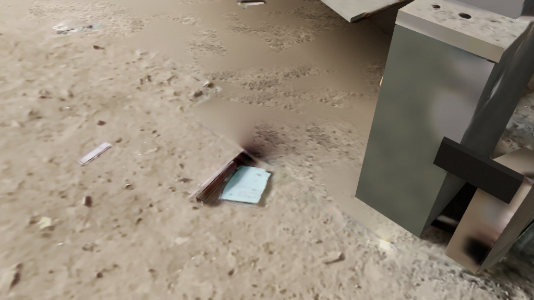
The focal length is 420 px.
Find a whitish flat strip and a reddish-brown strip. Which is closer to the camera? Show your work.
Whitish flat strip: at (101, 147), depth ≈ 64.7 cm
Reddish-brown strip: at (203, 194), depth ≈ 57.0 cm
Comparison: 57.0 < 64.7
Closer to the camera: reddish-brown strip
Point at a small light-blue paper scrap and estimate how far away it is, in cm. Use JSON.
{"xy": [245, 186], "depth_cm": 58.3}
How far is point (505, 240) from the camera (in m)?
0.467
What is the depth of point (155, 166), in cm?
62.1
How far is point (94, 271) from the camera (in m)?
0.494
